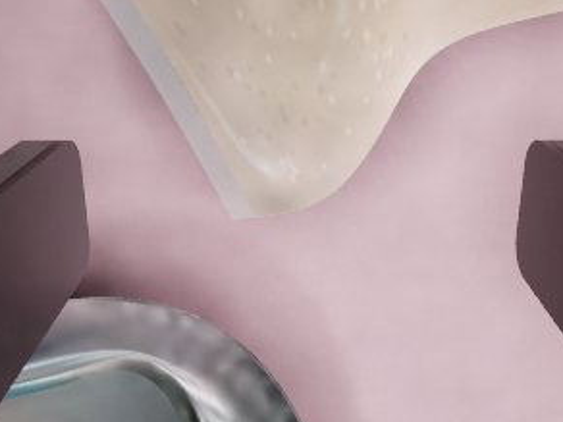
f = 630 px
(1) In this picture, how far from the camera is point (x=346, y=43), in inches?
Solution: 3.9 in
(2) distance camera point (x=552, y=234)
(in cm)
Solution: 8.5 cm
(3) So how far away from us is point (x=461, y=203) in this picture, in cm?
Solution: 12.6 cm
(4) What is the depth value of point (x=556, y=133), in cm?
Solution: 11.9 cm
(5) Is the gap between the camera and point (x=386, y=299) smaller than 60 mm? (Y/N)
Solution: N
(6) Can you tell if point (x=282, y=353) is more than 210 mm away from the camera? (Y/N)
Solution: N
